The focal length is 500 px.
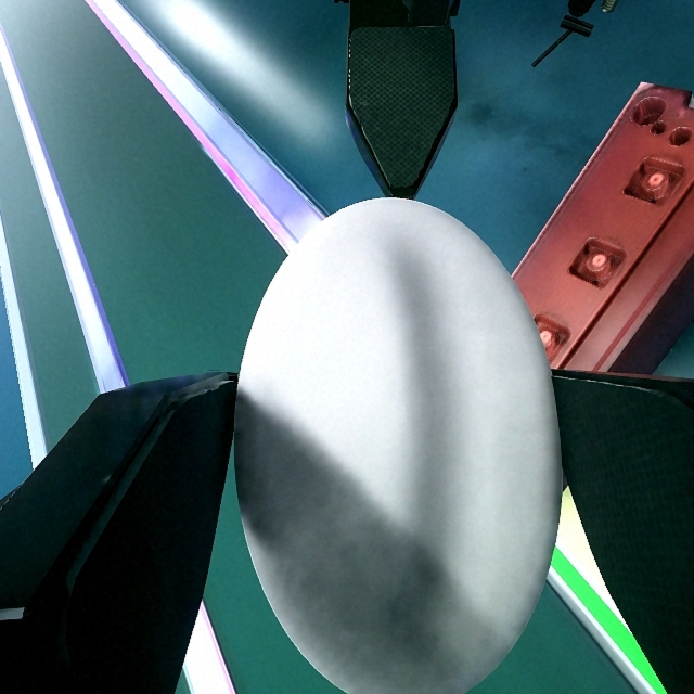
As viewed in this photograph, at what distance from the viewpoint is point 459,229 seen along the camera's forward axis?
0.277ft

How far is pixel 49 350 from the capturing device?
2.223 feet

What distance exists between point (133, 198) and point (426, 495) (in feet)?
2.129

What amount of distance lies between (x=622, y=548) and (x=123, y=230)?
66.3 cm

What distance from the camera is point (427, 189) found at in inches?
13.51

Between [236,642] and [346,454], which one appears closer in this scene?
[346,454]

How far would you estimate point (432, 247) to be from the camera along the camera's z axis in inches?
3.26

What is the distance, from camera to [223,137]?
1.707ft

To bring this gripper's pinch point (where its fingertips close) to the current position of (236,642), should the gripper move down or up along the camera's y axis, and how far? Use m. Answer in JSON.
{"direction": "down", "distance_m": 0.205}

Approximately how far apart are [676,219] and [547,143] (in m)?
0.131

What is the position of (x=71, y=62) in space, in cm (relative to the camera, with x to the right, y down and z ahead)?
(-49.4, -50.9, 90.1)

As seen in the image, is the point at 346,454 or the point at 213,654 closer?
the point at 346,454

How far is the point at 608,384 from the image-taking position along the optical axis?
0.062m

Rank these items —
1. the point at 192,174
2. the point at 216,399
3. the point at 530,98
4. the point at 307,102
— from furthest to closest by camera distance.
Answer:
the point at 192,174, the point at 307,102, the point at 530,98, the point at 216,399

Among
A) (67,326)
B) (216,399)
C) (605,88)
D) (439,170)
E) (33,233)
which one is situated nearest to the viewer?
(216,399)

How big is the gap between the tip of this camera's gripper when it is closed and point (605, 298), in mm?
145

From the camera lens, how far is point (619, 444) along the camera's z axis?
59 mm

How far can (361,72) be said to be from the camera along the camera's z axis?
13.1 cm

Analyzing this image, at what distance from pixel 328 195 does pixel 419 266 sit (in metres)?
0.339

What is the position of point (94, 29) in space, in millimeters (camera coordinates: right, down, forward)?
(-430, -541, 859)

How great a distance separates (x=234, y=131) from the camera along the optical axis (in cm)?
51.0

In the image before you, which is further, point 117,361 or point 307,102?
point 117,361

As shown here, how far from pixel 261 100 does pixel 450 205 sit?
26.8 centimetres

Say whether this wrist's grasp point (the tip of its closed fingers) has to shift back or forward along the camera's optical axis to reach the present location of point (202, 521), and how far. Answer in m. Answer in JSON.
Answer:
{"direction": "back", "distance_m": 0.023}

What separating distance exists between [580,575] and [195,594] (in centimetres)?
23.5

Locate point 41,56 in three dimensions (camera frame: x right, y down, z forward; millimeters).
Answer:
(-624, -593, 1029)

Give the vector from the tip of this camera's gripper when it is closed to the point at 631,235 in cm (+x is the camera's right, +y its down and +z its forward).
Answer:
(10.1, -4.9, 10.9)
